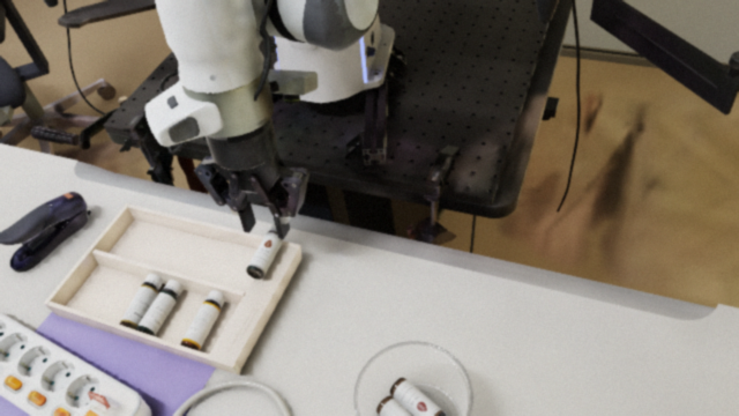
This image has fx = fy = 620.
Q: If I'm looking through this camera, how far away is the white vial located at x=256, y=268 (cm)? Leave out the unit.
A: 76.6
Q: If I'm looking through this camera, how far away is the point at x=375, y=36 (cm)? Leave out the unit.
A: 100.1
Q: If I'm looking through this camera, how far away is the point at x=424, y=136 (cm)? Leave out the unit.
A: 92.4
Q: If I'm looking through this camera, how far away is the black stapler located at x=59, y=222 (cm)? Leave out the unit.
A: 90.2
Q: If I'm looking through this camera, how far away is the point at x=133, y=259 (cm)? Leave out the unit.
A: 86.4
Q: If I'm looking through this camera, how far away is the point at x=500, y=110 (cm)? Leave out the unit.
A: 94.6
